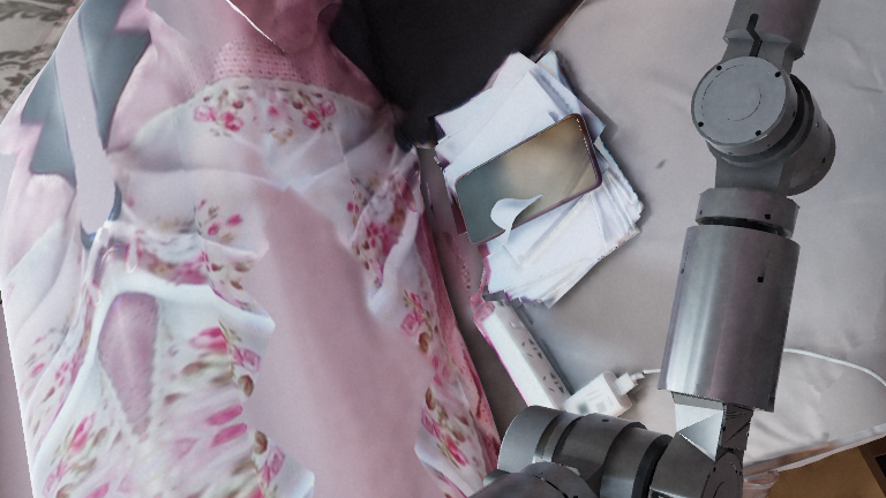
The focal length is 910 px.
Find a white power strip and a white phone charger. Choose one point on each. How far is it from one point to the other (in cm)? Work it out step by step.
White power strip: pixel (500, 329), depth ≈ 95.0 cm
White phone charger: pixel (610, 394), depth ≈ 87.3 cm
Gap across the image ≈ 11.6 cm
Depth gap = 95.0 - 87.3 = 7.7 cm
Distance = √(gap across the image² + depth gap²) = √(11.6² + 7.7²) = 13.9 cm
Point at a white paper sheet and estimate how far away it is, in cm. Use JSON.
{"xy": [503, 218], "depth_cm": 93.5}
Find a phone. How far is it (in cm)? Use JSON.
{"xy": [533, 160], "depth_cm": 92.1}
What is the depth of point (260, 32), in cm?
99.9
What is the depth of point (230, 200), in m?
0.91
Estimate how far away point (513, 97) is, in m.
0.96
